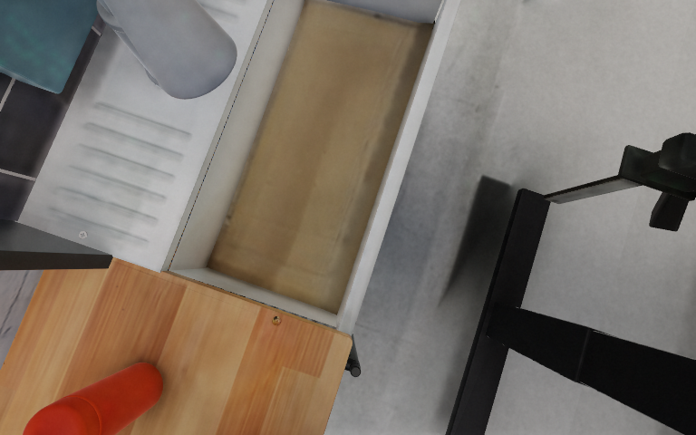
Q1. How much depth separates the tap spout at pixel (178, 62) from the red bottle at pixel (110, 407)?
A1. The gap is 6.0 centimeters.

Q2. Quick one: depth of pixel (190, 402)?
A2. Its depth is about 26.9 centimeters.

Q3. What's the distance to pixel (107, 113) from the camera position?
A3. I'd estimate 29.3 centimeters.

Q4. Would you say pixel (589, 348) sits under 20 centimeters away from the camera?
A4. No.

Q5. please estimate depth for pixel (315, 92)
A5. It's about 38.9 centimeters away.

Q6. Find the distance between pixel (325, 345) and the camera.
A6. Roughly 27.6 centimeters from the viewpoint.

